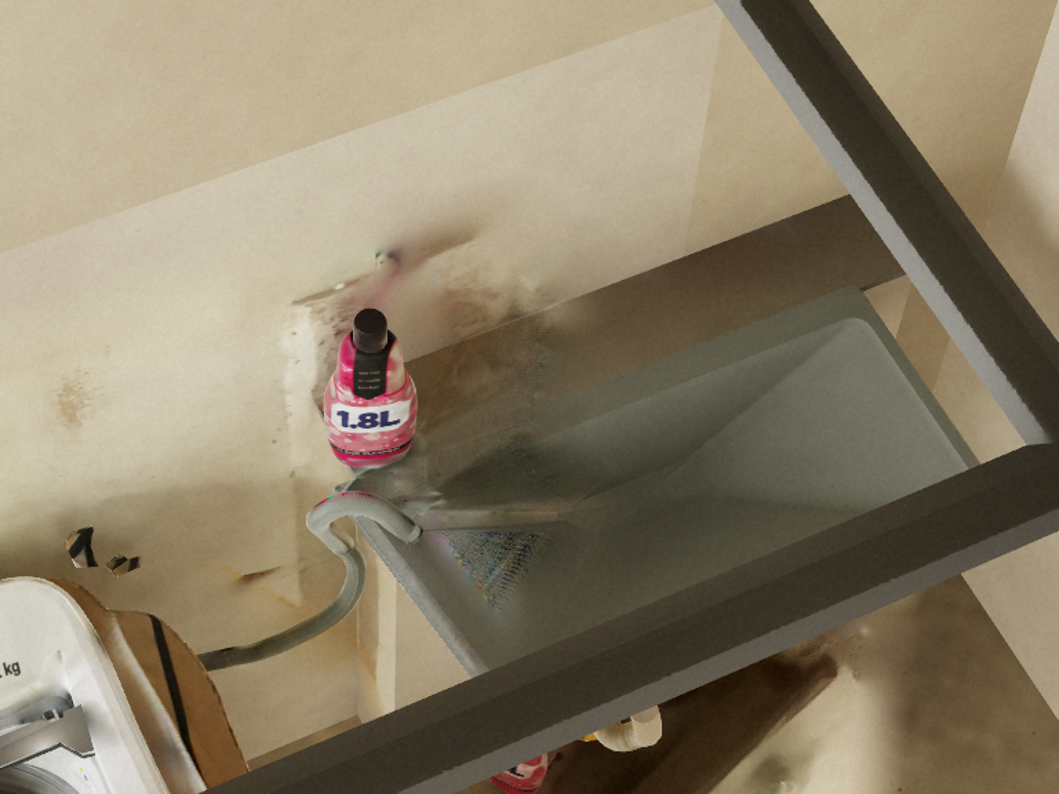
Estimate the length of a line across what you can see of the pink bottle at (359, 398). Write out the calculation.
True size ~ 11.6 cm
Opposite edges: (324, 398), (416, 398)
Size in the image = 416 - 324 = 92 px
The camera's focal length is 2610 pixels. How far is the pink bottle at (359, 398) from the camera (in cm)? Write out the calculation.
Distance from the camera = focal length * true size / size in the image = 2610 * 11.6 / 92 = 329.1 cm
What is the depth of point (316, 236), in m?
3.17
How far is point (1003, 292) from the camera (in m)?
1.62
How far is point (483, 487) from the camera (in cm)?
344.2
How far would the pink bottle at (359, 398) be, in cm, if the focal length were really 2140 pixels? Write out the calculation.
Distance from the camera = focal length * true size / size in the image = 2140 * 11.6 / 92 = 269.8 cm
